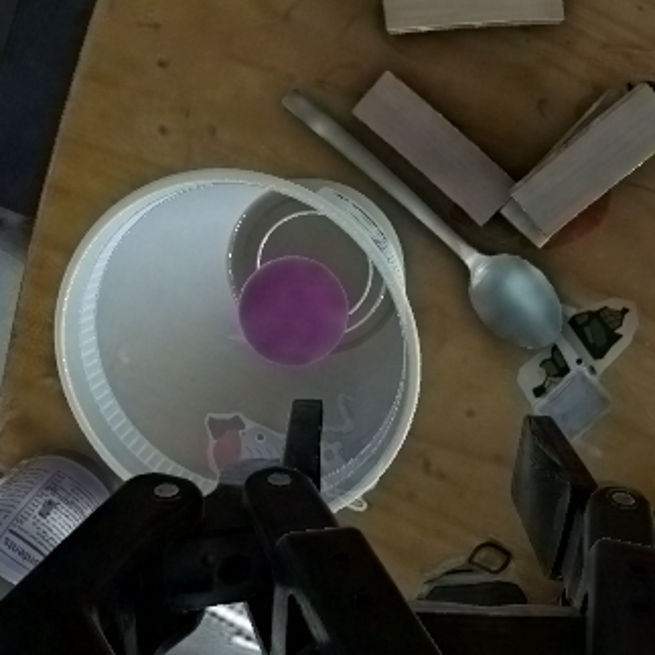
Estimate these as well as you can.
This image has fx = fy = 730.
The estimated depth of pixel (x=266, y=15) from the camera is 32 centimetres.
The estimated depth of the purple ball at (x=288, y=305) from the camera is 30 centimetres.
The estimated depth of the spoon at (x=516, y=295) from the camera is 33 centimetres.
